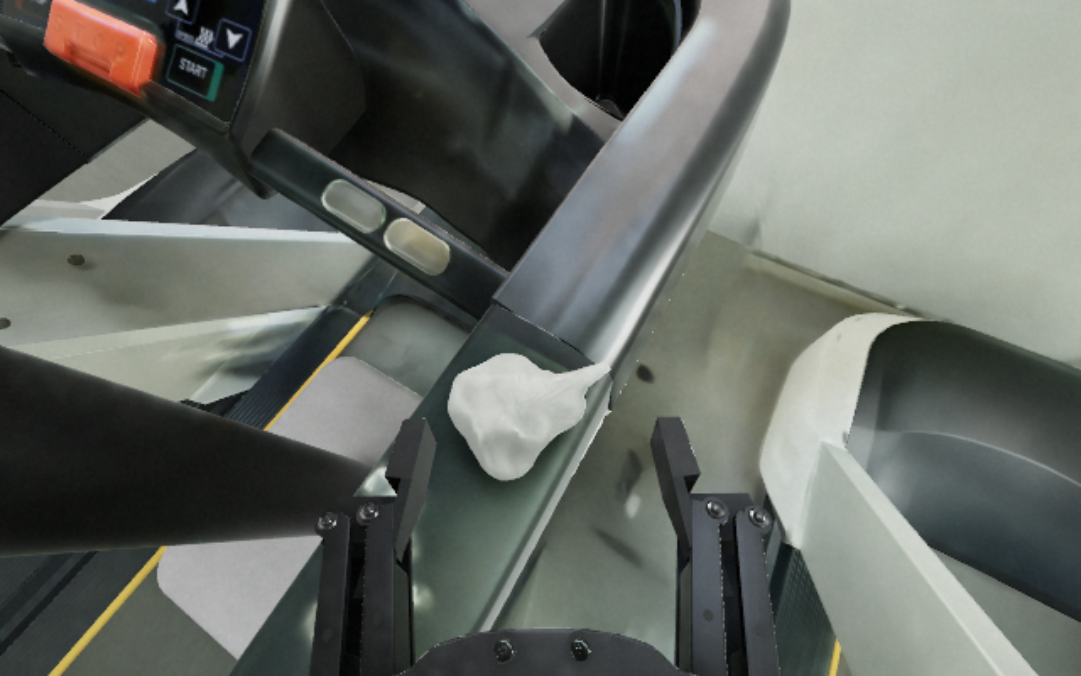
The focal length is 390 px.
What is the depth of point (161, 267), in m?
0.74
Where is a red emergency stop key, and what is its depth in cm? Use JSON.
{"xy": [105, 34], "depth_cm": 29.3}
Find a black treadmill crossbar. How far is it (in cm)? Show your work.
Position in the image: (330, 181)
Edge pixels: (360, 244), (391, 197)
Apparent size = √((391 - 360)² + (244 - 197)²) = 56 px
Real size ≈ 4.1 cm
Distance = focal length × real size / apparent size = 390 × 4.1 / 56 = 28.6 cm
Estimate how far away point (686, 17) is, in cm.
35.2
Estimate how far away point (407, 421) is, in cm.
12.0
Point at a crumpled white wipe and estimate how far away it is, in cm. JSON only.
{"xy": [500, 428], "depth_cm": 15.0}
